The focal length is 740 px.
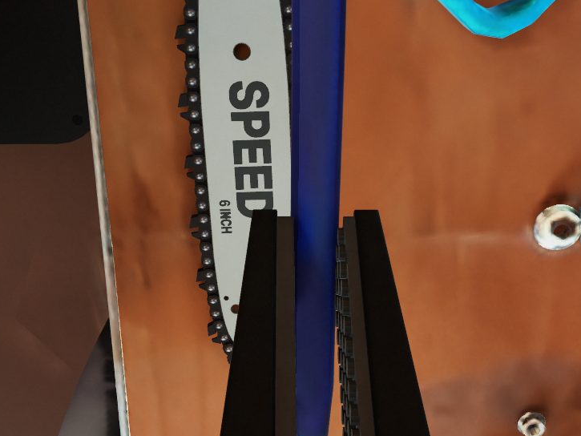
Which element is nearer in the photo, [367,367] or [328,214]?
[367,367]

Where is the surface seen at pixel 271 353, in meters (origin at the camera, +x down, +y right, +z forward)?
(0.021, -0.003, 0.114)

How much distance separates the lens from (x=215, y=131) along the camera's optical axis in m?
0.28

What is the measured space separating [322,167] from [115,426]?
42.18 inches

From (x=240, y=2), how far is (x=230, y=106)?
0.04 m

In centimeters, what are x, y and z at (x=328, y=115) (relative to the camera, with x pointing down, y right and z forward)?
(-1.8, 0.7, 12.9)

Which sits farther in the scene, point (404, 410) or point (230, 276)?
point (230, 276)

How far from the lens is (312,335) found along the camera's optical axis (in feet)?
0.48

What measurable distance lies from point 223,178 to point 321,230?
15.3 cm

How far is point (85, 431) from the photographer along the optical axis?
3.588 feet

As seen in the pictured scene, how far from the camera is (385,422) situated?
0.10 metres

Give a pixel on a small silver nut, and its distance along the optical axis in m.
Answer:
[533, 423], 0.331 m

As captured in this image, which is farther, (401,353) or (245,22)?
(245,22)

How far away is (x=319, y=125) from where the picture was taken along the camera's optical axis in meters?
0.13

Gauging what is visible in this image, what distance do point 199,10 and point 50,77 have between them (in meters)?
0.66

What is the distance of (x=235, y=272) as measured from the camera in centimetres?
30.3

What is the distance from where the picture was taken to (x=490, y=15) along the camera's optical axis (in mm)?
210

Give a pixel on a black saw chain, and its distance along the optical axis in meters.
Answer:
(214, 327), 0.313 meters

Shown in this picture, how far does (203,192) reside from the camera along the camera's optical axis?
0.945 feet
